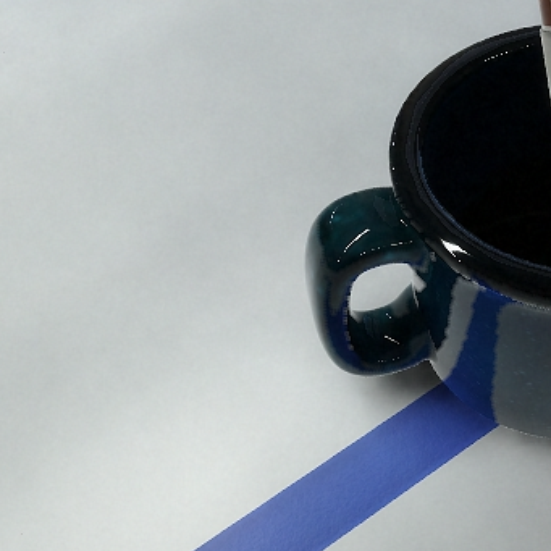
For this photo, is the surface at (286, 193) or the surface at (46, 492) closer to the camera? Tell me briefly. The surface at (46, 492) is closest.
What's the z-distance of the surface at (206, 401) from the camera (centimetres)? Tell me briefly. I'd say 28.1 cm.
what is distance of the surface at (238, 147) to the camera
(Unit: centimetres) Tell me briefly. About 35.5 cm from the camera.
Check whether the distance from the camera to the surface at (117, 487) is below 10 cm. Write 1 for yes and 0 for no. 0
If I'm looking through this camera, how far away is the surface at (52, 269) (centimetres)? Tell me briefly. Around 33.3 cm.
